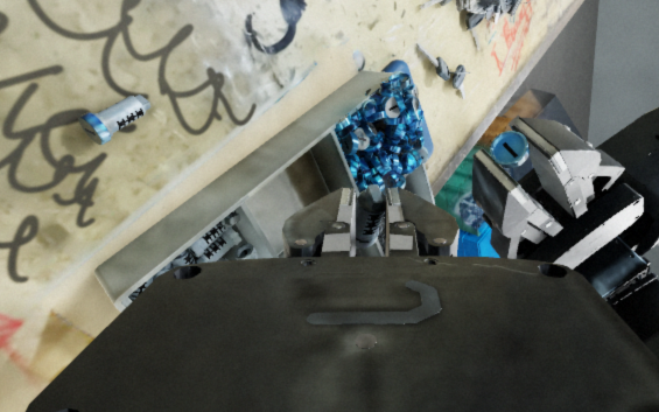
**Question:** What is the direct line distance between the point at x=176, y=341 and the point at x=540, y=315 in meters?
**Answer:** 0.06m

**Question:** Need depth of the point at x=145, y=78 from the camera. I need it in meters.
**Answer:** 0.25m

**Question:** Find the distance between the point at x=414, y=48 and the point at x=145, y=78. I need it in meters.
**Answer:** 0.25m

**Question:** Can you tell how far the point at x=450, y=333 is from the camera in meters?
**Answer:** 0.06m

